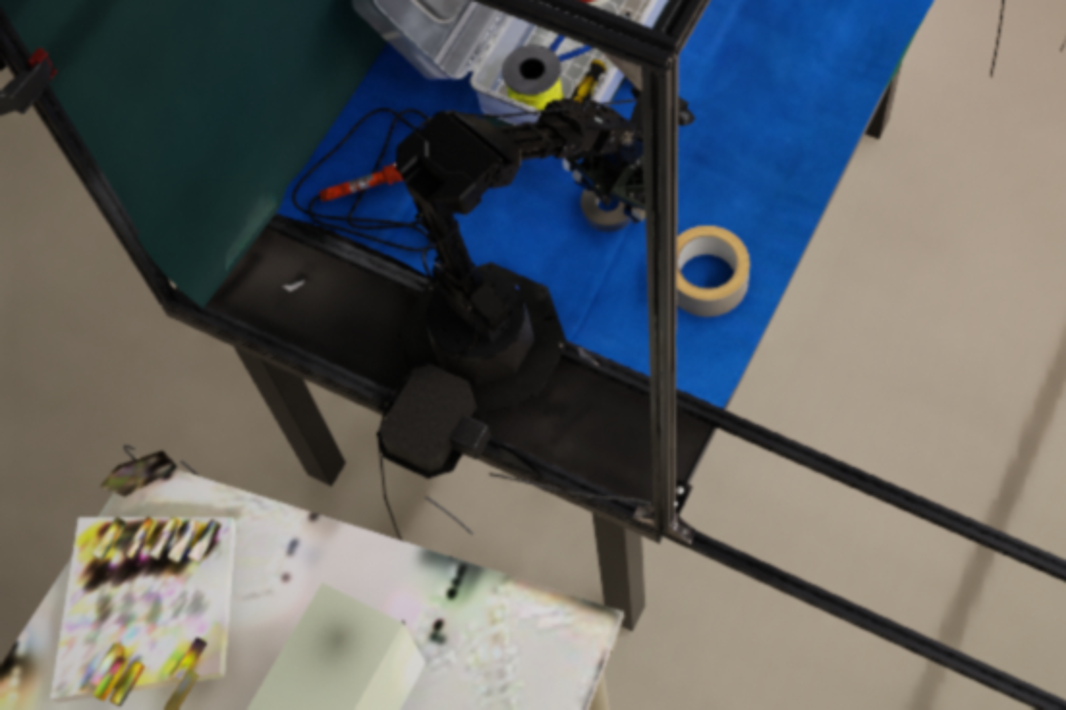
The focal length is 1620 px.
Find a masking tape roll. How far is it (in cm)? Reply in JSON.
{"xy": [723, 249], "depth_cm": 213.9}
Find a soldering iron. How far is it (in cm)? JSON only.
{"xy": [391, 170], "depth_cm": 220.7}
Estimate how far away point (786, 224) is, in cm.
218.3
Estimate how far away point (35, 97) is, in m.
1.67
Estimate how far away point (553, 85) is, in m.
2.18
